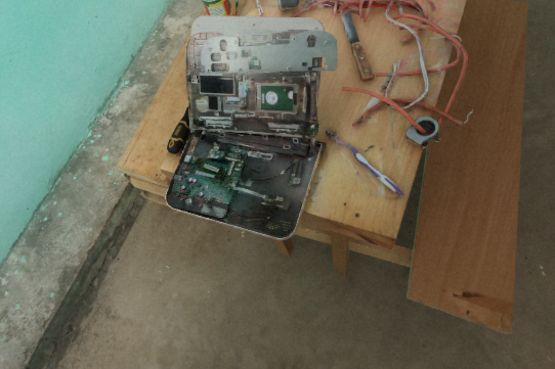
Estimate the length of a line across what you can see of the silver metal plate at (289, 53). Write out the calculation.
Real span ≈ 25.2 cm
Edges: (200, 55), (336, 50)
Span in the image = √((336 - 200)² + (55 - 50)²) = 136 px
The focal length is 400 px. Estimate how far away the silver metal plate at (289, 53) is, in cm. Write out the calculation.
Depth = focal length × real span / span in the image = 400 × 25.2 / 136 = 74.1 cm
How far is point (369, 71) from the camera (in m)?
0.81
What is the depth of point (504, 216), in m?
0.97
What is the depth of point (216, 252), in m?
1.53
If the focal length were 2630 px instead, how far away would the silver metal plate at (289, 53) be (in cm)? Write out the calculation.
Depth = focal length × real span / span in the image = 2630 × 25.2 / 136 = 487.3 cm
